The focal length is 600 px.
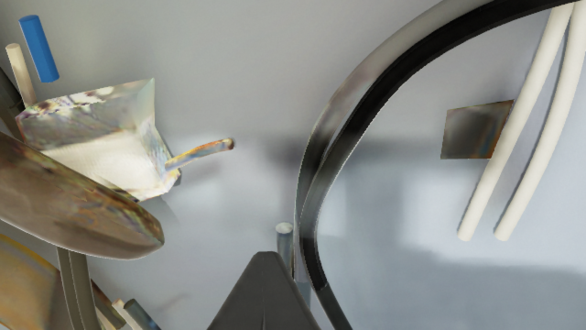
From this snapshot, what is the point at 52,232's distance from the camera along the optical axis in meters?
0.121

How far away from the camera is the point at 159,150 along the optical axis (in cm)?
12.0

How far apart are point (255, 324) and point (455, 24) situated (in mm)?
52

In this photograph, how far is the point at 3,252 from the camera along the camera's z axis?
15.0cm

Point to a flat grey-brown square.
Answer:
[466,137]

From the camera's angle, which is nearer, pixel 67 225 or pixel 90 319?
pixel 67 225

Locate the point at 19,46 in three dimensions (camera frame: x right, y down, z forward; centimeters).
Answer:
(-5.4, -2.3, 11.8)

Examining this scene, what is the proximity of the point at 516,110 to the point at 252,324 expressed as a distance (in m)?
0.054

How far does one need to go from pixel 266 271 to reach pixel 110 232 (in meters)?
0.036

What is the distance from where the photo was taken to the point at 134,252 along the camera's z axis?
4.82 inches

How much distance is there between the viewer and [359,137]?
10.4cm

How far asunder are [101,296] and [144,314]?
0.039ft

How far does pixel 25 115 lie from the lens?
0.119 metres

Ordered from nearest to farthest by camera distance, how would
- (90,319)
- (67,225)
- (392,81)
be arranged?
(392,81), (67,225), (90,319)

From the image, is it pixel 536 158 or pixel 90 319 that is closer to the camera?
pixel 536 158

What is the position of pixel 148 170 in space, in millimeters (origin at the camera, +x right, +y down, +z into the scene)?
(-28, 1, 118)

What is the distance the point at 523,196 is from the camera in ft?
0.346

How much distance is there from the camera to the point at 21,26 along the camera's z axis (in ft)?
0.367
